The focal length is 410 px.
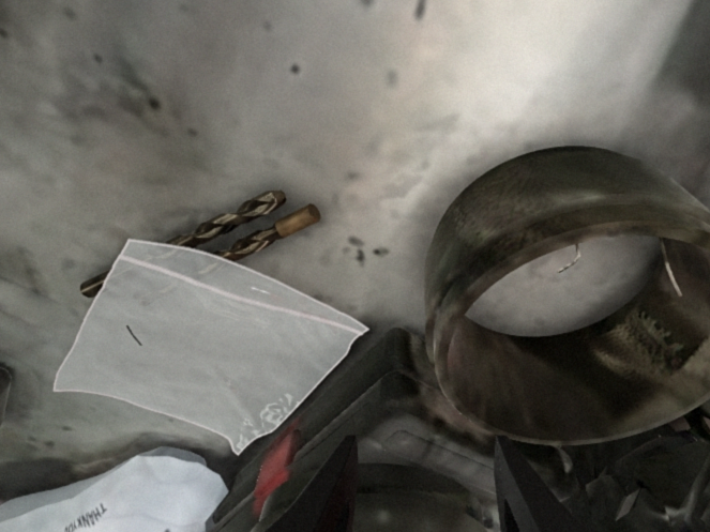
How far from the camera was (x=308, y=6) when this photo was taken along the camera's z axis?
0.424ft

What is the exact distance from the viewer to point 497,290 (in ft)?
0.639

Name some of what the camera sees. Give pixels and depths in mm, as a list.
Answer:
- clear plastic bag (155,297): 203 mm
- brown ring (701,282): 137 mm

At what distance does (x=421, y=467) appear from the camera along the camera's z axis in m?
0.202

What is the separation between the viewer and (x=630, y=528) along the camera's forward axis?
0.174 m

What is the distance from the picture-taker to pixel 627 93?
129 mm

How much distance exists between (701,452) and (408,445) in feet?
0.429

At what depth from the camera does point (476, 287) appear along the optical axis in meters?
0.122

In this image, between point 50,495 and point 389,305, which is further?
point 50,495

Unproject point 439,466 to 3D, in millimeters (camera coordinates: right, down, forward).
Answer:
(42, 90, 195)

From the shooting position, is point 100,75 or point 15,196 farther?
point 15,196

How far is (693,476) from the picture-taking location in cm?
15.9

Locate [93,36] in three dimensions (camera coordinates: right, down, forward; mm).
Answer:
(-85, -79, 147)

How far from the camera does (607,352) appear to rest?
183mm

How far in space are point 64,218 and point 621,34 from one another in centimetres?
23.3

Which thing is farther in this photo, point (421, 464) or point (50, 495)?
point (50, 495)

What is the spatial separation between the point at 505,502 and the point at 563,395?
3.64 inches

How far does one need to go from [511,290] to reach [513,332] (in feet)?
0.098
